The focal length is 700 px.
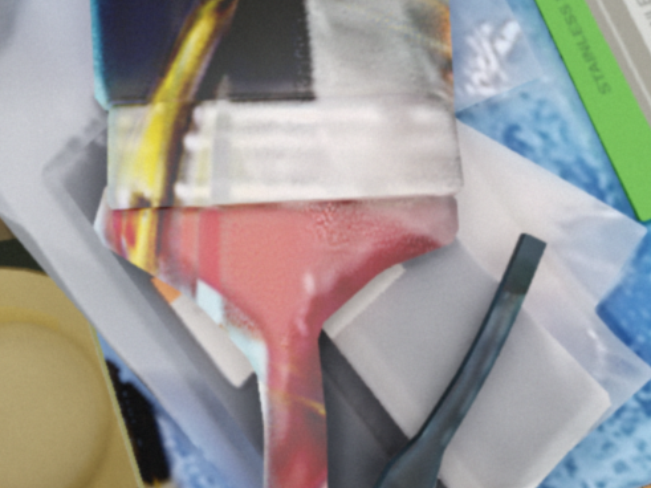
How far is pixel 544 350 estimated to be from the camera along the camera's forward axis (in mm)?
215

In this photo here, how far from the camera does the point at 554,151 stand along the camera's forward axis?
239mm

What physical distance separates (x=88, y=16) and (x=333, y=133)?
9.6 cm

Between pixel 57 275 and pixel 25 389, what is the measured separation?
0.566ft

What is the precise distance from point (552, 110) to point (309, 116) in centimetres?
8.9

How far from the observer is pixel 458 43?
236 millimetres

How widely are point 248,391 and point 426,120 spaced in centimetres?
9.8

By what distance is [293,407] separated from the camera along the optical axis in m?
0.196

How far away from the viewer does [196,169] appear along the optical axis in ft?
0.653

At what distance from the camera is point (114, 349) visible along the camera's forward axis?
22.1 centimetres

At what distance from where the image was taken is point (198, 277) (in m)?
0.199

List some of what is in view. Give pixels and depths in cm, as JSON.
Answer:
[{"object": "wide paintbrush", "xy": [304, 167], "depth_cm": 20.0}]

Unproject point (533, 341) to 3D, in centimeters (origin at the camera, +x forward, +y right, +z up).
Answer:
(21.5, 6.3, -3.0)

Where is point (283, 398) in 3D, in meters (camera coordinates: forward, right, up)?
(0.196, -0.012, -0.043)

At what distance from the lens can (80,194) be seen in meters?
0.219
